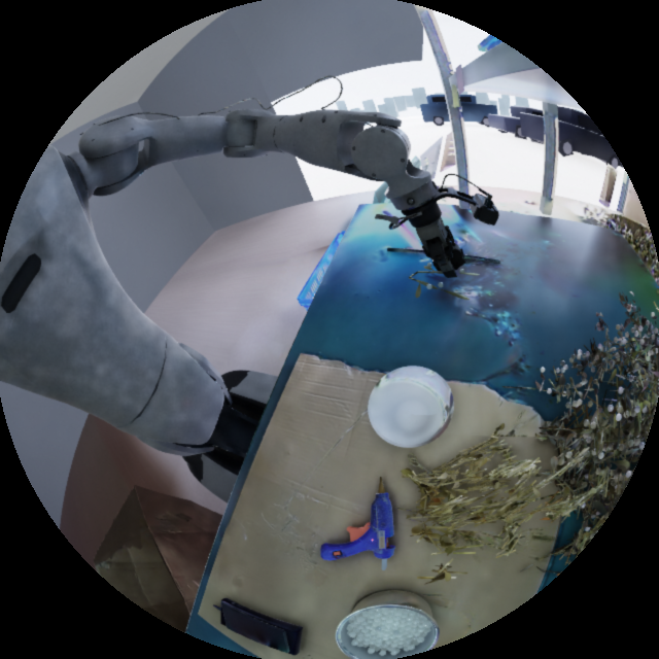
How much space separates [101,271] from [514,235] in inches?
36.48

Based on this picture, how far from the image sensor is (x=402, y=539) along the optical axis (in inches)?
8.38

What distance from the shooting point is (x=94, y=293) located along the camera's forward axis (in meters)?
0.19

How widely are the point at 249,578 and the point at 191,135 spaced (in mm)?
764

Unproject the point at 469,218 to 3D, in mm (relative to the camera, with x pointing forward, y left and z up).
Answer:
(600, -455, 361)

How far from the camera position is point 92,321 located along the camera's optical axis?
0.19 meters

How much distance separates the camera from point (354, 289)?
553mm

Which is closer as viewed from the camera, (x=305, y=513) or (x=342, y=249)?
(x=305, y=513)

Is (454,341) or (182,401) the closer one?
(182,401)

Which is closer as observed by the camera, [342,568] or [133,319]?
[342,568]

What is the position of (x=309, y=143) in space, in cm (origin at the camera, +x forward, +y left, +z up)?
(28.0, 3.1, 29.0)

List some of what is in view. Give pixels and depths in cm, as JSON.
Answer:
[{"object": "white bowl", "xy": [399, 396], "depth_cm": 34.3}, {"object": "blue glue gun", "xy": [379, 511], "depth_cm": 23.5}]

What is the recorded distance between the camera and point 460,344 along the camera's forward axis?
37.5 cm

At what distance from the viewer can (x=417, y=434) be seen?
296 millimetres

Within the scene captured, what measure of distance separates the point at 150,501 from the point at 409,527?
2.307ft

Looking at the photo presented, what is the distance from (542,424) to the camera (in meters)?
0.23

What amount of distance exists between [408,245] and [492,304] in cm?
29.7

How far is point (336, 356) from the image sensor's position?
451 mm
